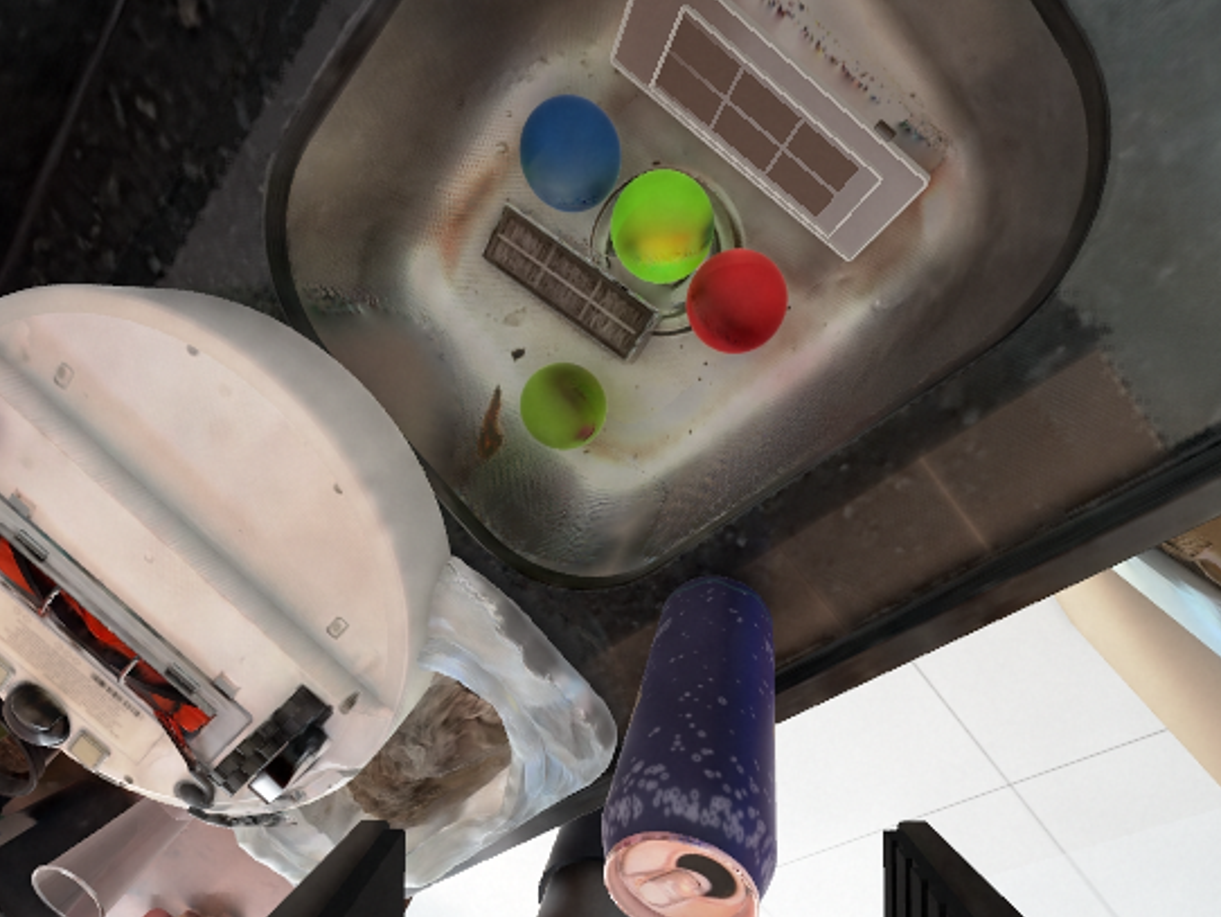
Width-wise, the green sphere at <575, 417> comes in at 6.6 cm.
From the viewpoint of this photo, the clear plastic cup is 51.7 cm away.
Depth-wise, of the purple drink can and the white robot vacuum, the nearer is the purple drink can.
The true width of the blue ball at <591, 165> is 6.6 cm.
